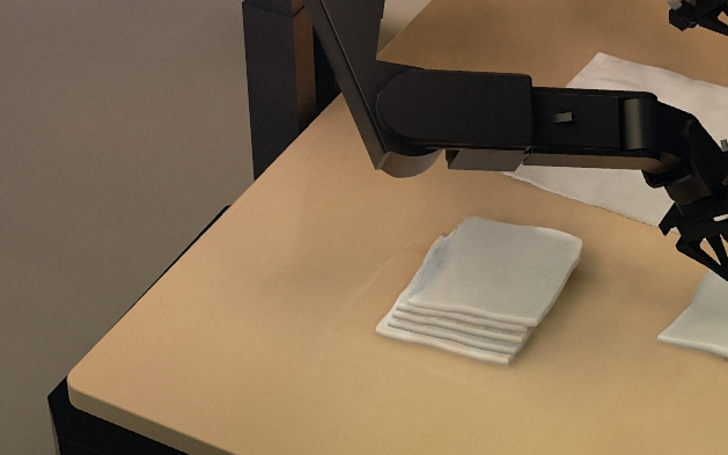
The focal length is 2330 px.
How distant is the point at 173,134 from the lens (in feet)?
13.828

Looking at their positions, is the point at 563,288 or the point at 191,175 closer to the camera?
the point at 563,288

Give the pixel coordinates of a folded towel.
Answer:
[501,259]

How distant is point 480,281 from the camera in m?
2.688

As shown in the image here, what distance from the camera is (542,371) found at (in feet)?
8.687

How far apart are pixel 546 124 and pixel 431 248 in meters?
0.334

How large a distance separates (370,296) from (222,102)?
1588 millimetres

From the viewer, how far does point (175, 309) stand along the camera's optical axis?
2.744 metres

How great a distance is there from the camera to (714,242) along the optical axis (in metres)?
2.648

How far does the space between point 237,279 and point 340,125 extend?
321 millimetres

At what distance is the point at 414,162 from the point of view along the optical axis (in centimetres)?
247.6

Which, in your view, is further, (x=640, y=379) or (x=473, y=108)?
(x=640, y=379)

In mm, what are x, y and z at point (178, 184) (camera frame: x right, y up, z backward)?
(-325, 75, -4105)

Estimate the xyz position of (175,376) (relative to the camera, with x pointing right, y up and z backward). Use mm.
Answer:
(-214, -169, -2657)

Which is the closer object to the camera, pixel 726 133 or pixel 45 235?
pixel 726 133

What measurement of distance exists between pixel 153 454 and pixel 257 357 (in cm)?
63.0

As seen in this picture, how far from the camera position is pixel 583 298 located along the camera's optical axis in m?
2.741

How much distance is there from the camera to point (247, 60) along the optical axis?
9.847 feet
